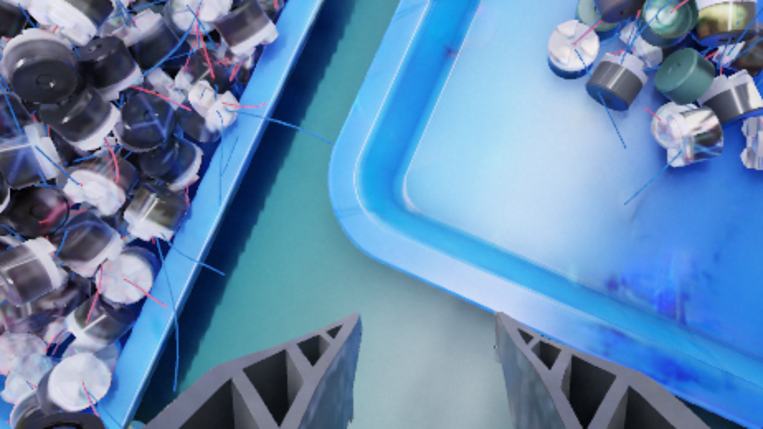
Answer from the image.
the spot at pixel 628,337 lateral side relative to the gripper = right
the spot at pixel 628,337 forward offset from the gripper tips along the approach axis = 0.066 m
